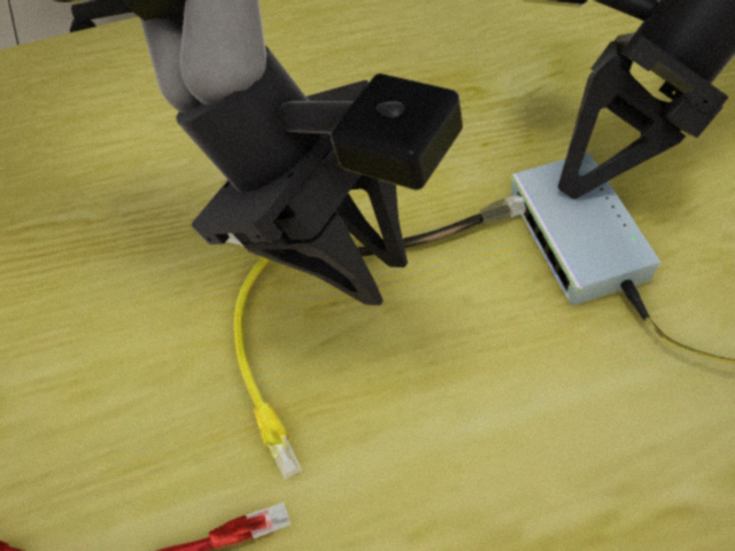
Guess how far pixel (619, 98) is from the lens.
46.8 centimeters
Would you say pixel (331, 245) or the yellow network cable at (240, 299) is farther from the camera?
the yellow network cable at (240, 299)
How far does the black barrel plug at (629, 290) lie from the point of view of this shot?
47.7 centimeters
